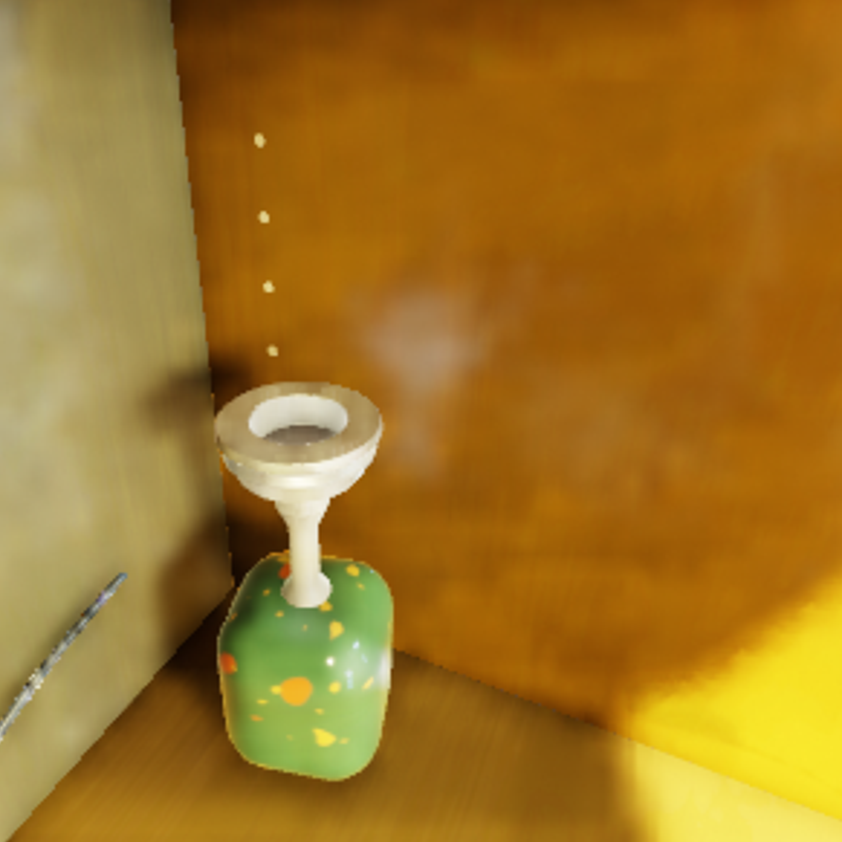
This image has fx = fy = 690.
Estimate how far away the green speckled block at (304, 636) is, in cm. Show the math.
Physical size ≈ 16.9 cm
Edge pixels: (301, 382), (307, 775)
Apparent size = √((307 - 301)² + (775 - 382)²) = 393 px
Distance from the camera = focal length × physical size / apparent size = 690 × 16.9 / 393 = 29.7 cm
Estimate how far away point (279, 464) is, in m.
0.231
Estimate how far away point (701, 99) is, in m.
0.211
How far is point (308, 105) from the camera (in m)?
0.269
